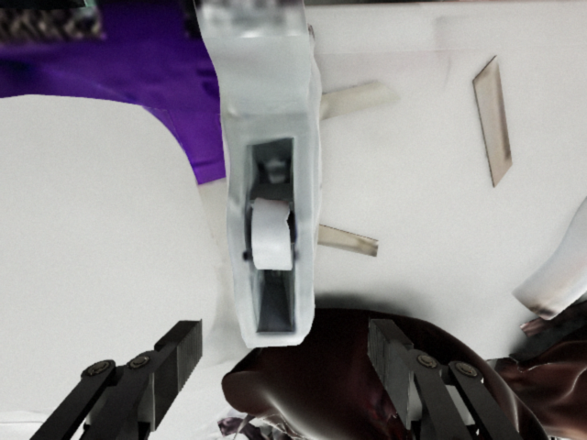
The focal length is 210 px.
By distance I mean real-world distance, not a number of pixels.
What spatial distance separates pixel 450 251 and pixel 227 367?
0.337 meters

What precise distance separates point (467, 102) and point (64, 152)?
1.121ft

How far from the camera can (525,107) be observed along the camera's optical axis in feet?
0.597

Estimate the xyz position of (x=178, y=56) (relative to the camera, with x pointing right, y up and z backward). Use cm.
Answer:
(-8.4, 11.9, -15.1)

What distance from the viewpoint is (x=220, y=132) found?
17.4 centimetres

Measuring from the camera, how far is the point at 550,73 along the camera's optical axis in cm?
17.2

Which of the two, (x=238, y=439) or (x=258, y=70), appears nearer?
(x=258, y=70)

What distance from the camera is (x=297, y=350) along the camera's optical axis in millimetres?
208

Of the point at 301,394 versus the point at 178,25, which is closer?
the point at 178,25

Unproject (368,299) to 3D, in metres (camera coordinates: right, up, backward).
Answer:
(0.095, -0.101, -0.265)

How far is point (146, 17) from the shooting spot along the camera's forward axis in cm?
14.2

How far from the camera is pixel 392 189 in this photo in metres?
0.205

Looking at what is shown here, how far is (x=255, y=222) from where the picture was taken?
121mm

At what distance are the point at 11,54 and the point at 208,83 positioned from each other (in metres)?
0.133

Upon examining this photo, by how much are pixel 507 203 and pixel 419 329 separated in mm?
163

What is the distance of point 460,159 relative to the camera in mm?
197
